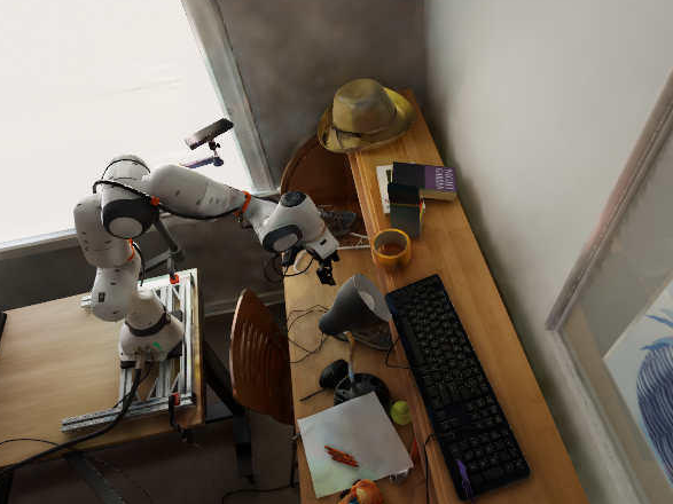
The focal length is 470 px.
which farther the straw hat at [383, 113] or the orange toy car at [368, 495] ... the straw hat
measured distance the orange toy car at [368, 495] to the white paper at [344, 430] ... 181 millimetres
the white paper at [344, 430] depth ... 1304 millimetres
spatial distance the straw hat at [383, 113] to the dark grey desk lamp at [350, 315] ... 685 millimetres
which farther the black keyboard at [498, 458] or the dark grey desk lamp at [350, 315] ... the dark grey desk lamp
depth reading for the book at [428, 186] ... 1239 millimetres
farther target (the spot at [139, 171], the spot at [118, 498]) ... the spot at [118, 498]
